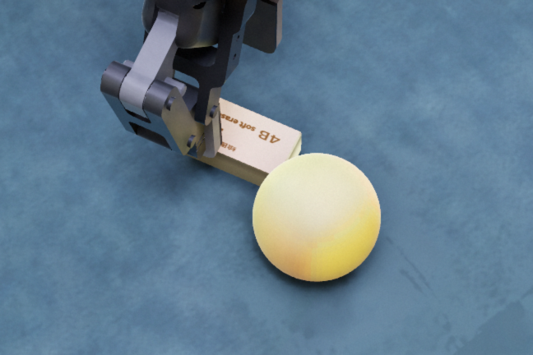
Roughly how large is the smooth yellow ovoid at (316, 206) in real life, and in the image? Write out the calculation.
Actual span ≈ 5.0 cm
Endpoints: (316, 152), (316, 280)
Span in the image = 280 - 152 = 128 px
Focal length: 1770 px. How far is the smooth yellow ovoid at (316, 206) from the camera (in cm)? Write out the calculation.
Depth = focal length × actual span / span in the image = 1770 × 5.0 / 128 = 69.1 cm
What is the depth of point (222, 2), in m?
0.624
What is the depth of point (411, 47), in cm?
76.1
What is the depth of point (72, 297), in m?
0.709
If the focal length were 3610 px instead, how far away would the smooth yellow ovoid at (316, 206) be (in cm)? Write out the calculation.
Depth = focal length × actual span / span in the image = 3610 × 5.0 / 128 = 141.0 cm
